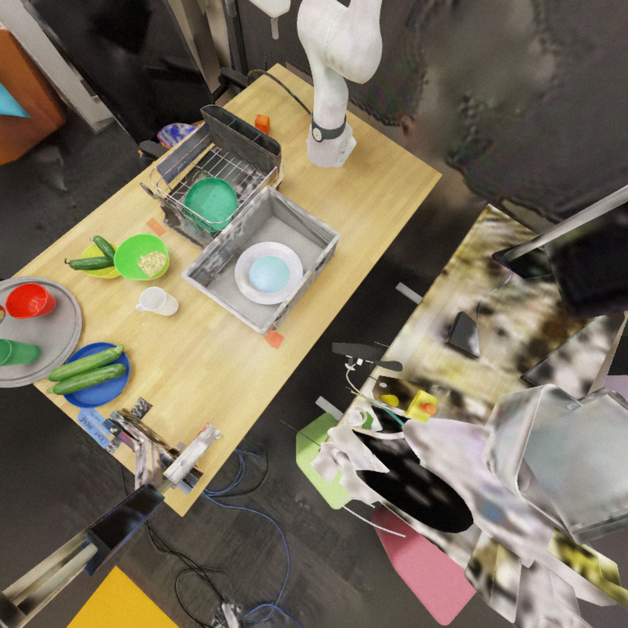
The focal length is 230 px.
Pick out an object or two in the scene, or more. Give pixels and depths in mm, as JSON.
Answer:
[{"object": "grey plastic bin", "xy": [244, 232], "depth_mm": 762}, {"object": "dish rack cutlery holder", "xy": [245, 139], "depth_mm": 734}, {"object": "plate", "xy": [259, 262], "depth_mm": 798}, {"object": "white mug", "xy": [148, 301], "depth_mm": 691}, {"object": "grey dish rack", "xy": [195, 145], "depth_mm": 800}, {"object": "green vegetable", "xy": [106, 374], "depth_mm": 642}]

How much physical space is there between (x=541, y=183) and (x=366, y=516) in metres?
1.799

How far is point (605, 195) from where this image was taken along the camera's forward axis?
81.7 cm

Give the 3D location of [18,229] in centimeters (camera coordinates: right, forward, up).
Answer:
(-201.4, 154.5, 57.7)

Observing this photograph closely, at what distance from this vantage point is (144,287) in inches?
29.69

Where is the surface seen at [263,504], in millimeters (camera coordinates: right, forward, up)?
(-282, 1272, -1071)

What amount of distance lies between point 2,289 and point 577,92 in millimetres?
1806

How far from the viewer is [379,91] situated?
0.926 m

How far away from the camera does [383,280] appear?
1657mm

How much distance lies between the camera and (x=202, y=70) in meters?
1.436

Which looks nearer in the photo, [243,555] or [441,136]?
[441,136]

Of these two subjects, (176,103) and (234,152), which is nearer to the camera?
(234,152)

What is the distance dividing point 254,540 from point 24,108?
3.012 metres

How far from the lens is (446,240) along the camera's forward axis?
1322 millimetres

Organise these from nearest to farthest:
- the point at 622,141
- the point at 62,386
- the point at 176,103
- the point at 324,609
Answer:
the point at 62,386 → the point at 622,141 → the point at 176,103 → the point at 324,609

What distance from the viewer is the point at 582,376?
0.777 metres

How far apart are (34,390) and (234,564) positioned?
1.498 meters

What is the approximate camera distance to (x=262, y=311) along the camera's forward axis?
76.2 centimetres
